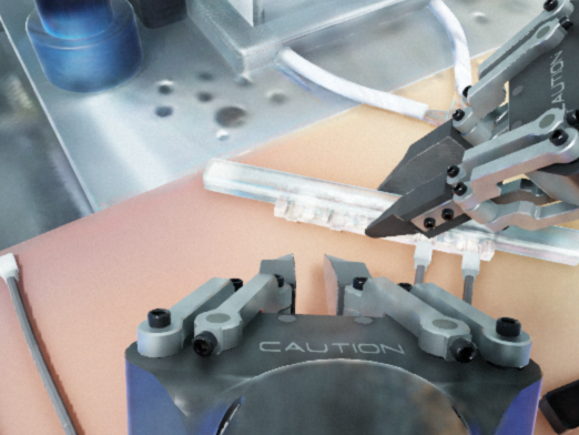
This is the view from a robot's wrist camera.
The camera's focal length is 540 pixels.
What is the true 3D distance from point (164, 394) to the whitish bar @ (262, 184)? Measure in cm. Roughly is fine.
About 19 cm
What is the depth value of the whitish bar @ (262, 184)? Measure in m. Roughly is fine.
About 0.28 m
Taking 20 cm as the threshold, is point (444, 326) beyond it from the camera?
Nope
